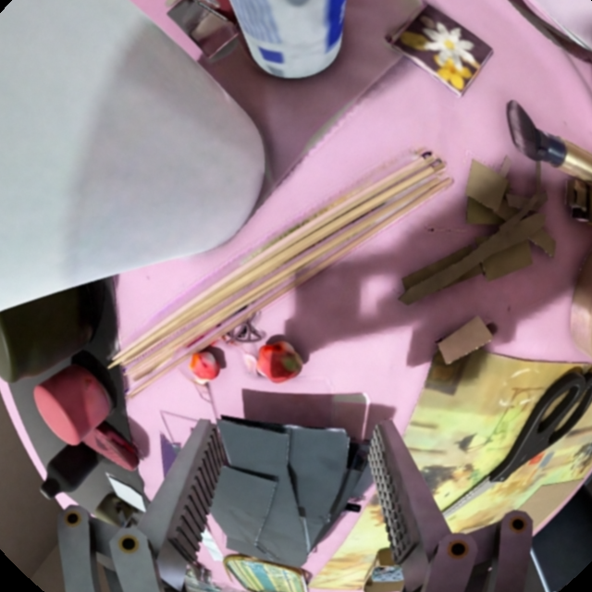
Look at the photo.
measured depth of the dark bottle at (59,479) - 0.16 metres.
z offset the dark card at (281,524) from the red rosebud at (288,362) - 0.04 metres.
distance from camera to pixel (503,176) - 0.11 metres.
viewer distance to pixel (291,52) - 0.09 metres.
pixel (581,191) camera depth - 0.10 metres.
